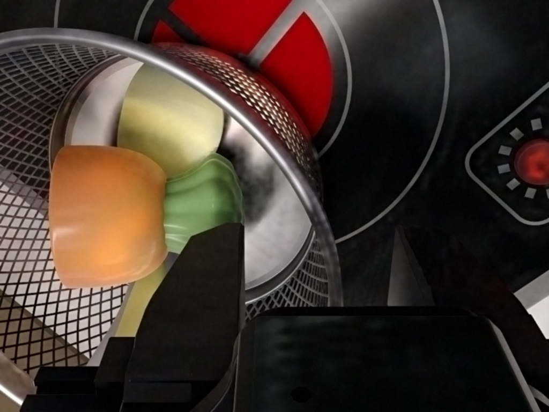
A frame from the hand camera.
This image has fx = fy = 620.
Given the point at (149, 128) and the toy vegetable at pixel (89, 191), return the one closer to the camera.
The toy vegetable at pixel (89, 191).
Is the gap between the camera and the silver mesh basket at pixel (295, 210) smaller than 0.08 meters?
No.
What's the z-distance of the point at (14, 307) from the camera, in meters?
0.172 meters.
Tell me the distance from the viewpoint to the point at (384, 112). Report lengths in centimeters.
15.8 centimeters.
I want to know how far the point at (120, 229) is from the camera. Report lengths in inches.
5.7 inches.
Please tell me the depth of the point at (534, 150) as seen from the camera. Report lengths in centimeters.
15.1 centimeters.
